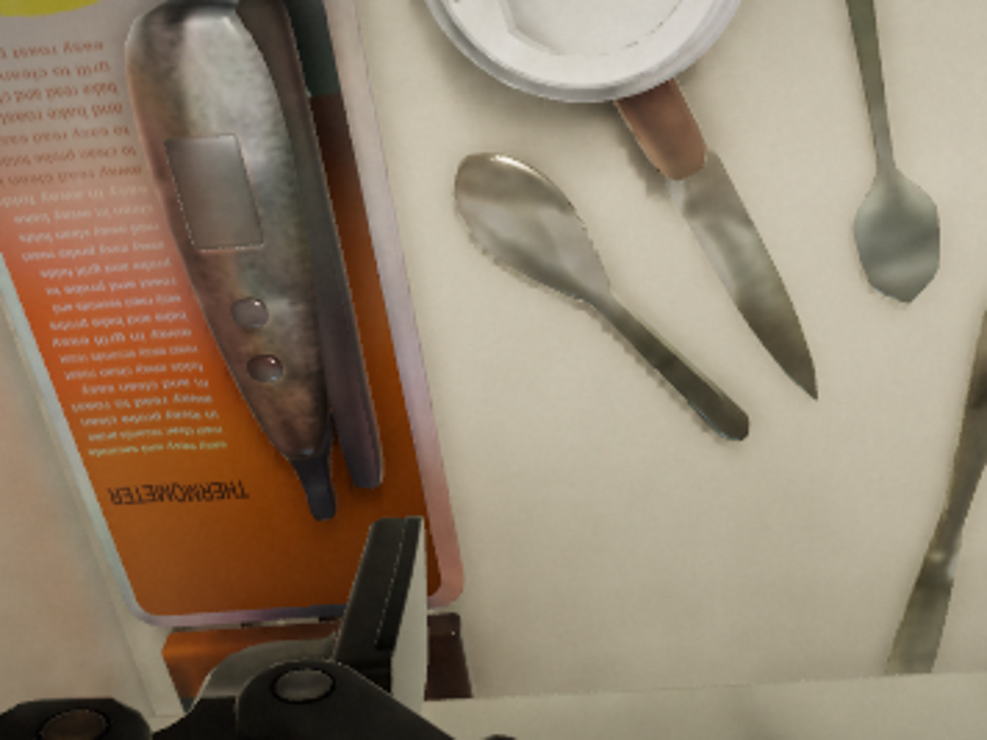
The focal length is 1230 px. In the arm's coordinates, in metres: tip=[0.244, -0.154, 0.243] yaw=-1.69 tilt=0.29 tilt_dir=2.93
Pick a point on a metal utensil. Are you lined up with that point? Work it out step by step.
Metal utensil: pixel (553, 248)
Going straight down, the gripper lands at: (658, 71)
Error right in the picture ≈ -0.027 m
Error up in the picture ≈ -0.062 m
Picture right, in the arm's axes = (cos(yaw), sin(yaw)) = (cos(-1.69), sin(-1.69)) = (-0.119, -0.993)
Picture up, in the arm's axes = (-sin(yaw), cos(yaw)) = (0.993, -0.119)
Move = error right × picture right + error up × picture up = -0.027 × (-0.119, -0.993) + (-0.062) × (0.993, -0.119) = (-0.058, 0.034) m
New position = tip + move = (0.244, -0.154) + (-0.058, 0.034) = (0.186, -0.120) m
Distance to move = √((-0.058)² + 0.034²) = 0.067 m
Lined up (within 0.02 m)? 0.067 ≥ 0.02, so no
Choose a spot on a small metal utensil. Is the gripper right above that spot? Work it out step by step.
Small metal utensil: pixel (883, 217)
Going straight down, the gripper lands at: (658, 71)
Error right in the picture ≈ 0.073 m
Error up in the picture ≈ -0.050 m
Picture right, in the arm's axes = (cos(yaw), sin(yaw)) = (cos(-1.69), sin(-1.69)) = (-0.119, -0.993)
Picture up, in the arm's axes = (-sin(yaw), cos(yaw)) = (0.993, -0.119)
Move = error right × picture right + error up × picture up = 0.073 × (-0.119, -0.993) + (-0.050) × (0.993, -0.119) = (-0.058, -0.067) m
New position = tip + move = (0.244, -0.154) + (-0.058, -0.067) = (0.186, -0.221) m
Distance to move = √((-0.058)² + (-0.067)²) = 0.089 m
Lined up (within 0.02 m)? 0.089 ≥ 0.02, so no
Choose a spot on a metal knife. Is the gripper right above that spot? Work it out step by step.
Metal knife: pixel (919, 627)
Going straight down, the gripper lands at: (658, 71)
Error right in the picture ≈ 0.115 m
Error up in the picture ≈ -0.220 m
Picture right, in the arm's axes = (cos(yaw), sin(yaw)) = (cos(-1.69), sin(-1.69)) = (-0.119, -0.993)
Picture up, in the arm's axes = (-sin(yaw), cos(yaw)) = (0.993, -0.119)
Move = error right × picture right + error up × picture up = 0.115 × (-0.119, -0.993) + (-0.220) × (0.993, -0.119) = (-0.232, -0.088) m
New position = tip + move = (0.244, -0.154) + (-0.232, -0.088) = (0.012, -0.242) m
Distance to move = √((-0.232)² + (-0.088)²) = 0.248 m
Lined up (within 0.02 m)? 0.248 ≥ 0.02, so no
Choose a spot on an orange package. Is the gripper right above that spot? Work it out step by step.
Orange package: pixel (151, 314)
Going straight down, the gripper lands at: (658, 71)
Error right in the picture ≈ -0.153 m
Error up in the picture ≈ -0.089 m
Picture right, in the arm's axes = (cos(yaw), sin(yaw)) = (cos(-1.69), sin(-1.69)) = (-0.119, -0.993)
Picture up, in the arm's axes = (-sin(yaw), cos(yaw)) = (0.993, -0.119)
Move = error right × picture right + error up × picture up = -0.153 × (-0.119, -0.993) + (-0.089) × (0.993, -0.119) = (-0.070, 0.163) m
New position = tip + move = (0.244, -0.154) + (-0.070, 0.163) = (0.174, 0.009) m
Distance to move = √((-0.070)² + 0.163²) = 0.177 m
Lined up (within 0.02 m)? 0.177 ≥ 0.02, so no
